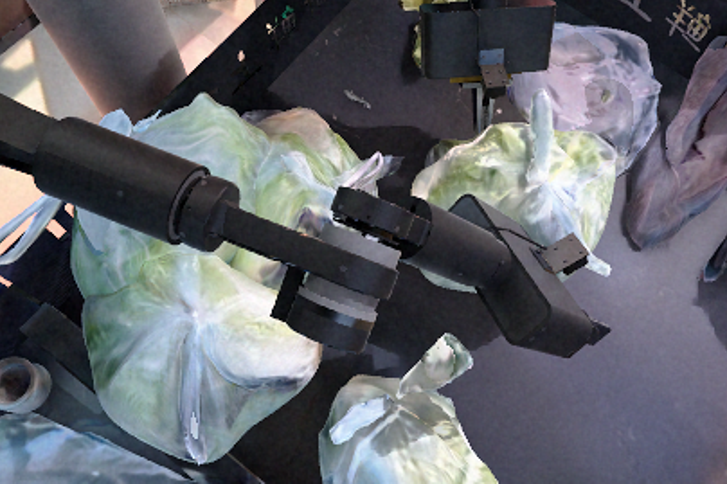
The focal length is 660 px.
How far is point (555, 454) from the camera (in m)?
0.728
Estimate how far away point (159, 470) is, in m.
0.694
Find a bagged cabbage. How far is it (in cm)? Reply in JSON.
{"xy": [211, 360], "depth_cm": 60.5}
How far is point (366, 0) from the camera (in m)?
0.946
